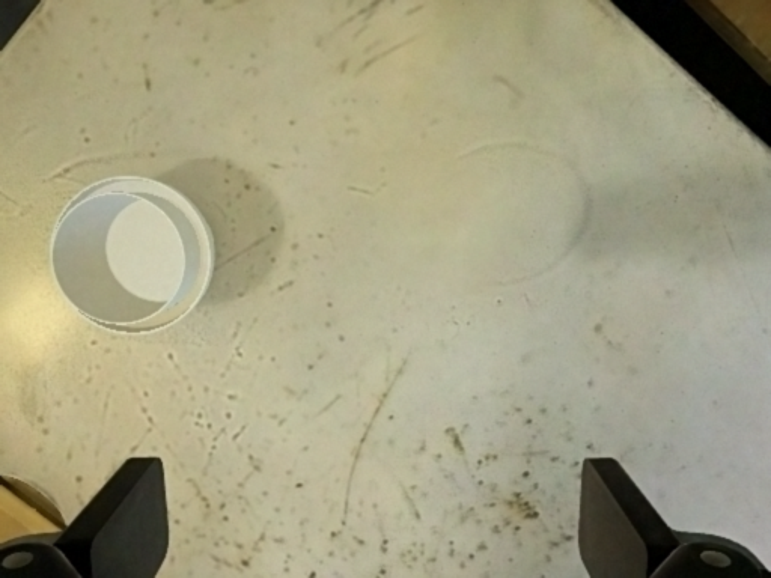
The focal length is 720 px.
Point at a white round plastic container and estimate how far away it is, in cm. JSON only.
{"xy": [125, 231], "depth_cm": 37.4}
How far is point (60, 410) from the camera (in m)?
0.39
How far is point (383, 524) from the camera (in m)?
0.40
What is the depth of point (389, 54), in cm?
37.1
